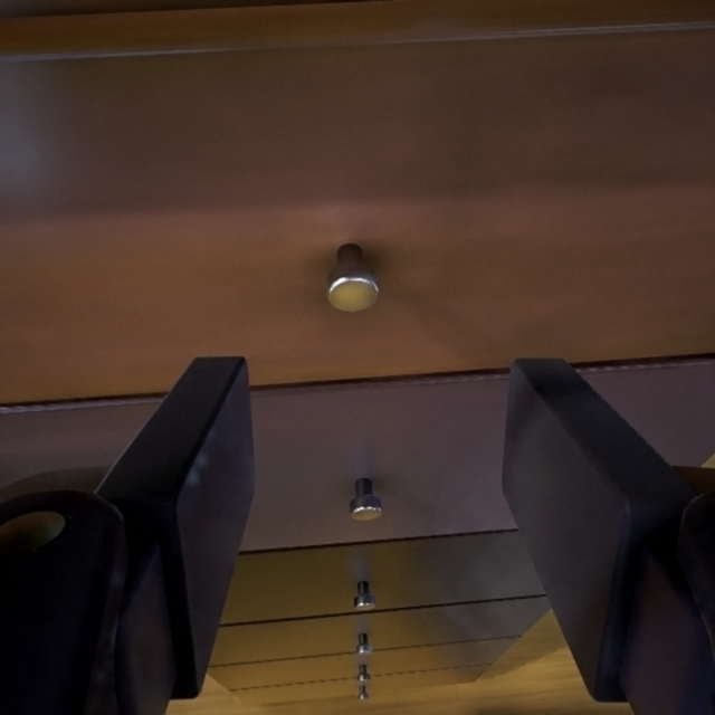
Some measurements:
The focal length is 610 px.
distance from camera to point (235, 270)?
approx. 0.171 m
what is distance between the cabinet bottom drawer at (436, 678) and point (235, 270)
approx. 0.866 m
If you stretched a string from point (149, 29) straight to point (301, 136), how long would it be?
approx. 0.037 m
How far does the camera sit from the cabinet bottom drawer at (436, 678)?
approx. 0.873 m
Tell me if point (182, 47) is nearer to the camera than 0.2 m. Reply YES or NO.
YES
Range to point (673, 24)?
approx. 0.125 m
What's the z-distance of point (296, 487) from the camera?
approx. 0.293 m
Farther one, point (149, 29) or point (324, 421)?
point (324, 421)
